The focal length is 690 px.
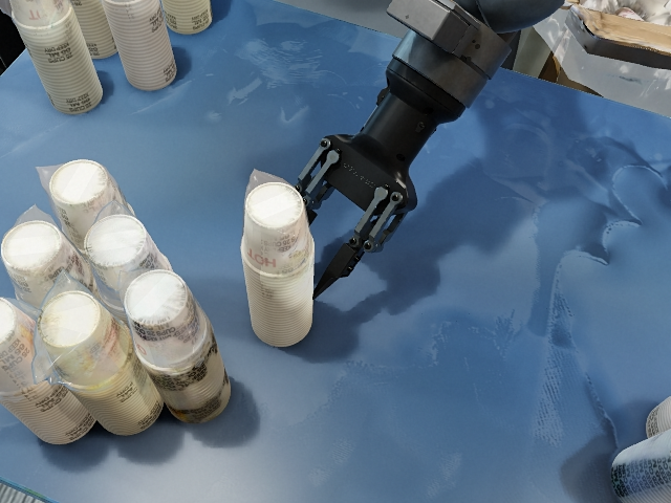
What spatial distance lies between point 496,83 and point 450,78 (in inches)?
11.98

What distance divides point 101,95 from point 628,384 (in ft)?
1.99

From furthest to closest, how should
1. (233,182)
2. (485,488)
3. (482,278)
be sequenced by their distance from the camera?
(233,182), (482,278), (485,488)

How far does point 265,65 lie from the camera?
2.612 ft

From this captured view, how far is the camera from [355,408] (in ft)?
1.93

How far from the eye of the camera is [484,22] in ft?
1.75

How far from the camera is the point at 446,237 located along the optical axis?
679 mm

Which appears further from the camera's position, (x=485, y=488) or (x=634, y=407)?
(x=634, y=407)

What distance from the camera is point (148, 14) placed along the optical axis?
69.1 cm

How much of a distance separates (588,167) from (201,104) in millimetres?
422

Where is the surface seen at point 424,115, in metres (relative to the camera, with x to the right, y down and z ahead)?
(0.068, -0.104, 0.530)

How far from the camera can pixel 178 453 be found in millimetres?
564

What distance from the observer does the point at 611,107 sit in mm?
774

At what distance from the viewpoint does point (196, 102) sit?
0.77m

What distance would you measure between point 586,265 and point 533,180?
0.11 meters

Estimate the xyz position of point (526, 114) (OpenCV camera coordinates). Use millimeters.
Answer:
(211, -151, 765)

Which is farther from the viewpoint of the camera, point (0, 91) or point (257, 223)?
point (0, 91)

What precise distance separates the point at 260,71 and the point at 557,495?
0.53 metres

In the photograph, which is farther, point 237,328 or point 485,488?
point 237,328

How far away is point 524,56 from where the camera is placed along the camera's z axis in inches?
44.94

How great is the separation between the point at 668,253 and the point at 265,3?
542 millimetres

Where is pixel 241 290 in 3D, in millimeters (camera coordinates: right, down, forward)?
(-87, 37, 643)

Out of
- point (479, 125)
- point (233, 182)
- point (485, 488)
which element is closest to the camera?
point (485, 488)
